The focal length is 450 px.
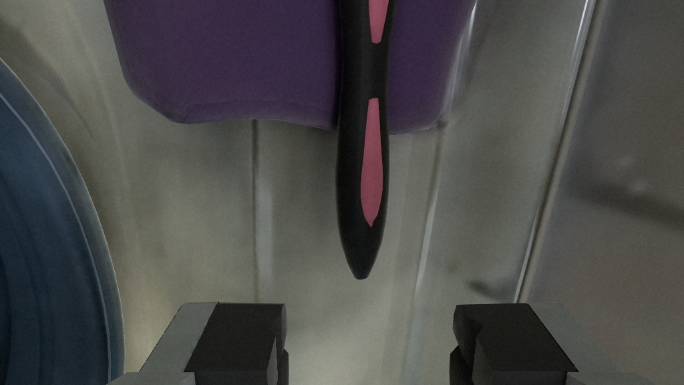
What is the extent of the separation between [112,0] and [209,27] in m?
0.018

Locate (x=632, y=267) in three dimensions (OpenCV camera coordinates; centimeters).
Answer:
(8.7, 2.3, 13.5)

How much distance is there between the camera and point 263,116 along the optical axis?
3.81 inches

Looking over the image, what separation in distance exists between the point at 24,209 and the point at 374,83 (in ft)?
0.460

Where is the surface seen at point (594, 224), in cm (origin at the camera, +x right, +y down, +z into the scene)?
(7.9, 1.0, 14.0)

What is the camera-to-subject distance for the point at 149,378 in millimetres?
49

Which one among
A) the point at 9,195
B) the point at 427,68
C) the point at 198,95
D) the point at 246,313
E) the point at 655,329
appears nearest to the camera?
the point at 246,313

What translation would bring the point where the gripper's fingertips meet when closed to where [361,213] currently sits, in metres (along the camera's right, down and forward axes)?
(0.000, -0.018, 0.036)

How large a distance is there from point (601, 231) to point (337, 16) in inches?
4.15

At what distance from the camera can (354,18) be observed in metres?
0.087

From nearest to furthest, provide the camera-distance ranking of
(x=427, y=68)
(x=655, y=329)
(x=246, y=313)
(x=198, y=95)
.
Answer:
(x=246, y=313) < (x=198, y=95) < (x=427, y=68) < (x=655, y=329)

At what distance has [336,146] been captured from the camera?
103mm

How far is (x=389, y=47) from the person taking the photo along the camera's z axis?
0.093 m

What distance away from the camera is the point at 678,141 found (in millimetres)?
120

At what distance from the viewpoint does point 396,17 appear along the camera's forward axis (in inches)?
3.99

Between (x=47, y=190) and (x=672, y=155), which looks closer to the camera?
(x=672, y=155)

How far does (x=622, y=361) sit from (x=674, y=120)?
0.077 metres

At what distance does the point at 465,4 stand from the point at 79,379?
0.194m

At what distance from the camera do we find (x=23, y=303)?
0.610 ft

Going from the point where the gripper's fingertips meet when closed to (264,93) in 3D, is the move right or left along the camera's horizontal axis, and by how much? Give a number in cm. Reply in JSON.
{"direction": "left", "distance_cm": 2.0}

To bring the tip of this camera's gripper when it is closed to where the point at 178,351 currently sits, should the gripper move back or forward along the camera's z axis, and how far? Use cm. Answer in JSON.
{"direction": "back", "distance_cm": 1.8}

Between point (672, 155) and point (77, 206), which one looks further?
point (77, 206)

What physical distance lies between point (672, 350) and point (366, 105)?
0.118m

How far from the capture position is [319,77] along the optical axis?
9.7 centimetres

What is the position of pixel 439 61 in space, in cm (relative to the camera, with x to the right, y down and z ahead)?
(2.5, -3.4, 11.5)

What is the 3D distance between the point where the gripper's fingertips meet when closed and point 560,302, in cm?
11.0

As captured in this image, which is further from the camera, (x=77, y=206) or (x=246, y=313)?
(x=77, y=206)
